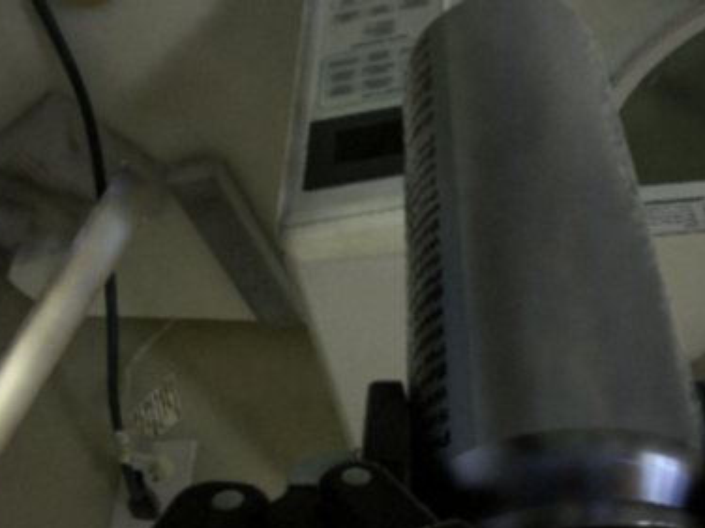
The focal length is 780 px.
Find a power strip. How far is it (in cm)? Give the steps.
Location: (263, 285)
Edge pixels: (215, 259), (260, 230)
Size in the image = √((260 − 215)² + (259 − 230)²) = 54 px
Actual size ≈ 5.2 cm
Distance = focal length × actual size ÷ size in the image = 780 × 5.2 ÷ 54 = 75.1 cm
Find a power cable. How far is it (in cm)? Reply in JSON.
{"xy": [66, 60], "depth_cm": 57.2}
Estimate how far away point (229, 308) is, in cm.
85.9
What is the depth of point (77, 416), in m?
0.84
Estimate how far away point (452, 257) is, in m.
0.15
